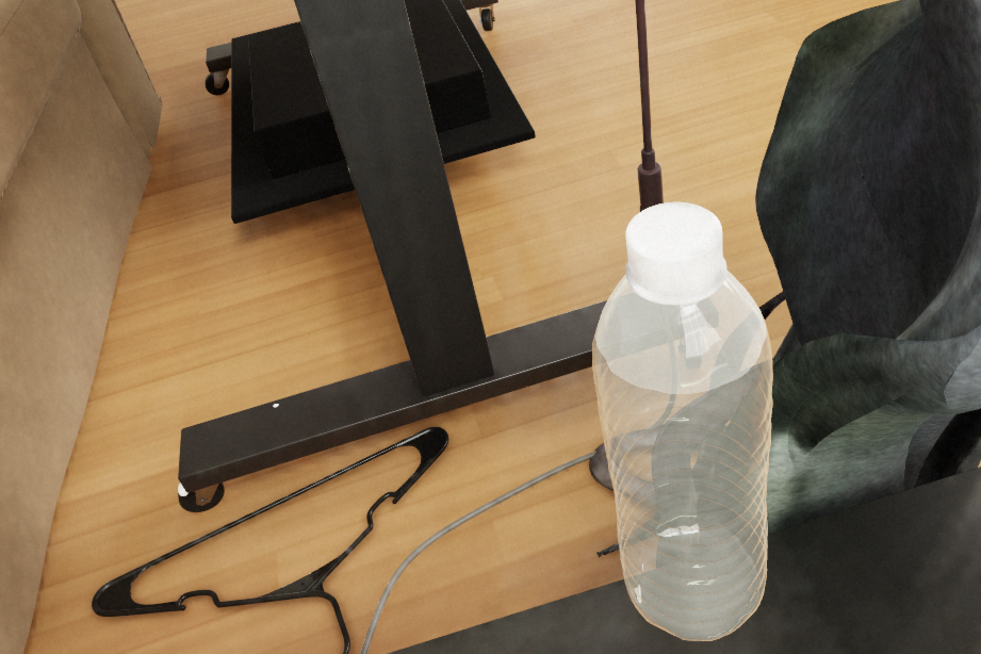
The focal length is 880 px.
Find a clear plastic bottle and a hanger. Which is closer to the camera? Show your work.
Clear plastic bottle: at (674, 469), depth ~ 29.4 cm
Hanger: at (110, 598), depth ~ 94.0 cm
Comparison: 29.4 < 94.0
Closer to the camera: clear plastic bottle
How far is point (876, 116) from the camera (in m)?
0.44
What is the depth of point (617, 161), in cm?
148.5
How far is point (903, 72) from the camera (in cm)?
40.9
